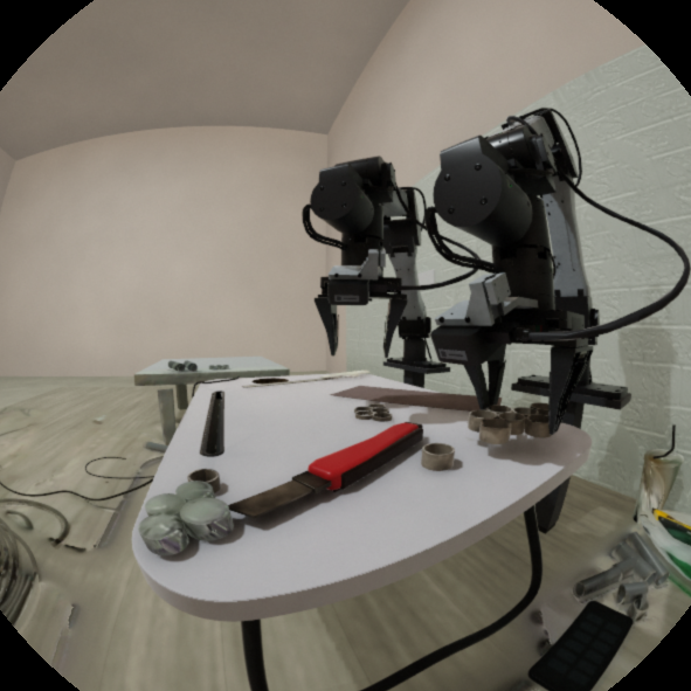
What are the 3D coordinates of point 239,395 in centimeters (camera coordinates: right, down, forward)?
(-17.4, 8.2, 46.0)

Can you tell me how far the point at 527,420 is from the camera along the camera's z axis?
217mm

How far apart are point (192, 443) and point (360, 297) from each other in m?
0.219

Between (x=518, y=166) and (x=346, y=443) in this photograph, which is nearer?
(x=518, y=166)

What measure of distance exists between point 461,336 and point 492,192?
0.097 metres

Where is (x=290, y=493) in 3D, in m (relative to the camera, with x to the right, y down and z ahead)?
(-0.032, 0.086, 0.155)

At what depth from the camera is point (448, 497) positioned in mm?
161

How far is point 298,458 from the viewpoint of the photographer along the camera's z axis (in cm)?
22.7

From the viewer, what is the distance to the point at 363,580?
3.96 inches

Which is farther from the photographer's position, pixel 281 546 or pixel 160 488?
pixel 160 488

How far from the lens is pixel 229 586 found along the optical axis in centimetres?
8.6

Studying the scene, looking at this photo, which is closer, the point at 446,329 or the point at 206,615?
the point at 206,615

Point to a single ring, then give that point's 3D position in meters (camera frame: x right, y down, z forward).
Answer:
(432, 455), at (0.063, 0.080, 0.200)

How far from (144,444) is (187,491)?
0.862 m

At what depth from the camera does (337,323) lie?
41.1 cm

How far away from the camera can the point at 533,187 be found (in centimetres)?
20.6

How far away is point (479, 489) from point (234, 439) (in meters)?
0.220

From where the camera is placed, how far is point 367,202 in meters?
0.314

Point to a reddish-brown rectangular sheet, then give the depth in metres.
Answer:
(448, 402), 0.399 metres
